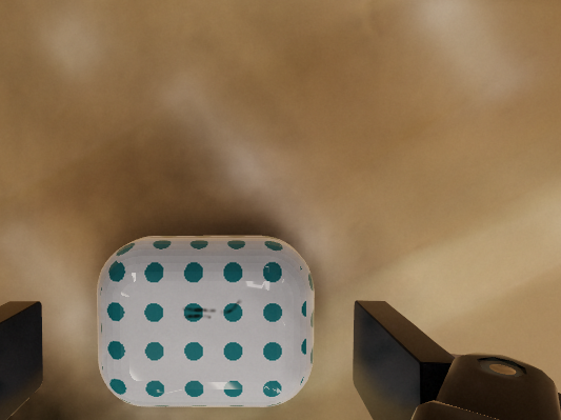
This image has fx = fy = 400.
Distance from the claw tips to the point at 521,80 is estimated at 0.13 meters.
Distance from the claw tips to the point at 26,24 is estimated at 0.11 meters.
